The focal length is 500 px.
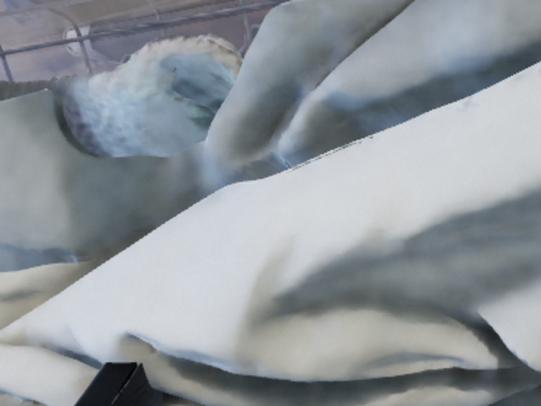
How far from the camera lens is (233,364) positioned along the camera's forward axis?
0.278 feet

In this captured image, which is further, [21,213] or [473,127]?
[21,213]

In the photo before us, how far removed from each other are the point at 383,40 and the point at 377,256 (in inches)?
1.95

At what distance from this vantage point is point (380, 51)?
0.104 meters

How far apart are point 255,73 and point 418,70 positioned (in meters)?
0.039

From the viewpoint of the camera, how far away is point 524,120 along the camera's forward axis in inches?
3.09

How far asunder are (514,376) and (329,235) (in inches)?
3.26

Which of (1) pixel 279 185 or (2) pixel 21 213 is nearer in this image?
(1) pixel 279 185

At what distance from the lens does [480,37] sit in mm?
93

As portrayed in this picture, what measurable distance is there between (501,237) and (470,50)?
0.118 ft

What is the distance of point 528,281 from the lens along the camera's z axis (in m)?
0.104

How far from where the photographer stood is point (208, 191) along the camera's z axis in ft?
0.464

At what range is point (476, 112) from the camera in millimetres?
82

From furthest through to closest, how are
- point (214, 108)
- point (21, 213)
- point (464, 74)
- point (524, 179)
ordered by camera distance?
1. point (214, 108)
2. point (21, 213)
3. point (464, 74)
4. point (524, 179)

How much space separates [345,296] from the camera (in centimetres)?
9.1

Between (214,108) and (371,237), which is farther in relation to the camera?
(214,108)

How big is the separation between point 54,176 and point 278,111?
5.6 centimetres

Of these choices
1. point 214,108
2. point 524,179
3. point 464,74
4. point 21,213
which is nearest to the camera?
point 524,179

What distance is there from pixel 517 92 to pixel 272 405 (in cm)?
7.6

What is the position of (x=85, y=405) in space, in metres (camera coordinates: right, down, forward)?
(-0.030, 0.032, 0.081)

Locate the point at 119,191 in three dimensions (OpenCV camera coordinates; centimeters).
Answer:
(-3.9, -0.3, 13.6)

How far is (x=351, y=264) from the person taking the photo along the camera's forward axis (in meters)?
0.081

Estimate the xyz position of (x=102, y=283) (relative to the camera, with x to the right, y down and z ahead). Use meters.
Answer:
(-0.034, 0.017, 0.107)
